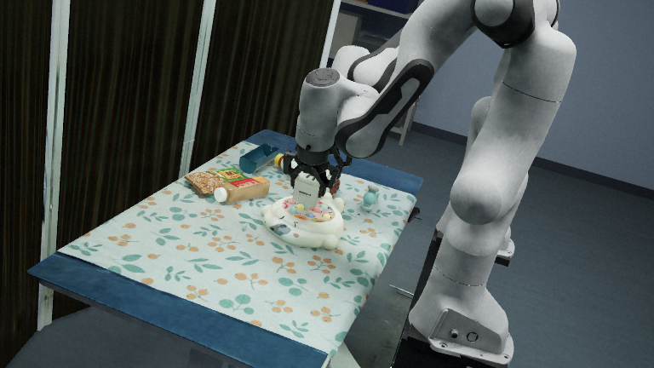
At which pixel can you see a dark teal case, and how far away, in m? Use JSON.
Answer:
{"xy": [261, 152], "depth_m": 2.000}

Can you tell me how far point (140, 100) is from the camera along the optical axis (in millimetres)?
2059

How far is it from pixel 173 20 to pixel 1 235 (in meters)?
0.843

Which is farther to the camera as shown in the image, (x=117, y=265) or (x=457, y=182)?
(x=117, y=265)

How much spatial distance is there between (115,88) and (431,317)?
1263 millimetres

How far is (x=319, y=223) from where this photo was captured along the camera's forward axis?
155.4 cm

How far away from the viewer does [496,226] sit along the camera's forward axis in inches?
47.87

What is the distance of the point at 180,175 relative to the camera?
2.330m

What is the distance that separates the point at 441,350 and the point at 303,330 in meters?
0.276

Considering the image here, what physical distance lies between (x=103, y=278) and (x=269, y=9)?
4.230 ft

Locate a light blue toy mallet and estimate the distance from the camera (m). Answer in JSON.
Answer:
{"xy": [367, 200], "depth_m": 1.778}

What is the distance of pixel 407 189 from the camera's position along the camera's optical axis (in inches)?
80.04

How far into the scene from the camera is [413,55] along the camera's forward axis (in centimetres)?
117.4

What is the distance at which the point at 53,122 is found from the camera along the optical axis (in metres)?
1.828

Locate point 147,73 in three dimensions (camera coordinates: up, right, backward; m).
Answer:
(0.361, -0.586, -2.036)

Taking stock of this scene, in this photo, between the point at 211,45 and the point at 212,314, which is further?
the point at 211,45

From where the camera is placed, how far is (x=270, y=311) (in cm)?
125.6

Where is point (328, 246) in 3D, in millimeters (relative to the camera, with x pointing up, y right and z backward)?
(-155, 3, -1538)

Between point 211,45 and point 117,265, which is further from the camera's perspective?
point 211,45

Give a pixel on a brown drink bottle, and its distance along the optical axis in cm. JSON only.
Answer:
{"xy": [258, 186], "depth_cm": 170.2}
